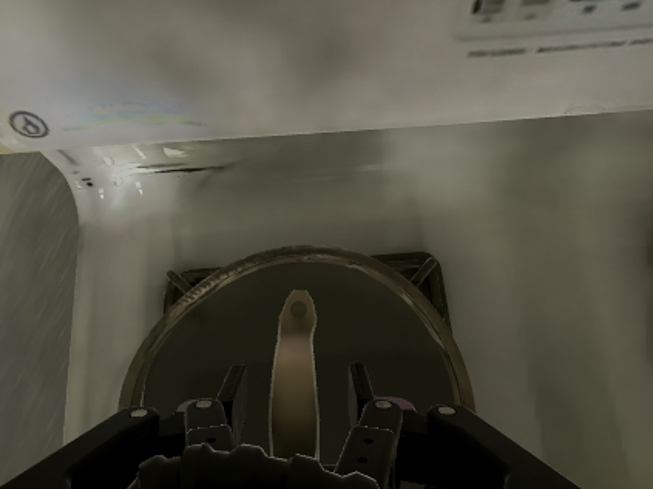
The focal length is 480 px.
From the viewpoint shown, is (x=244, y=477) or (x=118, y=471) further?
(x=118, y=471)

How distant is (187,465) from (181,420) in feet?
0.253

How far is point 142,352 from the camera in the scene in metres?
0.229

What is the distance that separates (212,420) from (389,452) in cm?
5.3

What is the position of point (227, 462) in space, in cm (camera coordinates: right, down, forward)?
(-1.7, 3.7, 8.1)

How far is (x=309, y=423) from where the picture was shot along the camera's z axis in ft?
0.616

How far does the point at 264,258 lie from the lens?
0.813 feet

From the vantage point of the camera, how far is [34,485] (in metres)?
0.108

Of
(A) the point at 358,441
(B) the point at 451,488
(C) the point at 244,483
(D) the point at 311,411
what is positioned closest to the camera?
(C) the point at 244,483

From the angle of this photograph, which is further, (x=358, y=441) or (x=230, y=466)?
(x=358, y=441)

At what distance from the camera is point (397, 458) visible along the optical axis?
146 mm

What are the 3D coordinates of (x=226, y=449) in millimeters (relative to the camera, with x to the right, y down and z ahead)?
(-25, 50, 117)

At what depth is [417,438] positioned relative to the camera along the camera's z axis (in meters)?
0.143

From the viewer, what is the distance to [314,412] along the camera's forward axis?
18.9 cm

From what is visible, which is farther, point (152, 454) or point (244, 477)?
point (152, 454)

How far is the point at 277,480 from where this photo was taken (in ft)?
0.260

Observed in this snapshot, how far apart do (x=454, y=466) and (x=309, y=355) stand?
3.04 inches

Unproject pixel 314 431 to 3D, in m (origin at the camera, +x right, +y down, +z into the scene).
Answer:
(-0.005, 0.072, 0.187)

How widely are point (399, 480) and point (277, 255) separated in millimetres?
128

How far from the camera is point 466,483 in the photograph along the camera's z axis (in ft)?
0.486

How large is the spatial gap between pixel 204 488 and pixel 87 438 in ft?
0.221

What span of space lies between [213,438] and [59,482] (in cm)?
3.6

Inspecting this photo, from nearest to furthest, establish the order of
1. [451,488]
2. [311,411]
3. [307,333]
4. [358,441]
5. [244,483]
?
[244,483]
[358,441]
[451,488]
[311,411]
[307,333]
